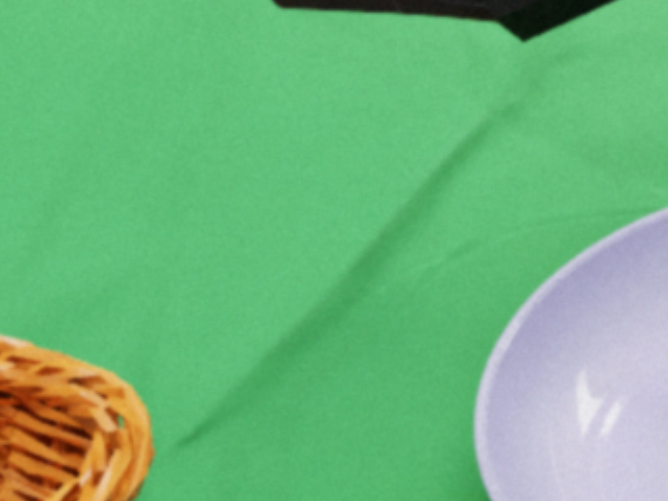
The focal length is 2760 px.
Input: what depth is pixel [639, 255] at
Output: 82.3 cm
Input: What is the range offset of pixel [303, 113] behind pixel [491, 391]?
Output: 17.5 cm
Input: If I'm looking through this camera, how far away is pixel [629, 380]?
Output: 80.3 cm
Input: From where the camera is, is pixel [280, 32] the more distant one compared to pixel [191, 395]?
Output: yes
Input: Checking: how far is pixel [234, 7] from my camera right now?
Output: 101.4 cm
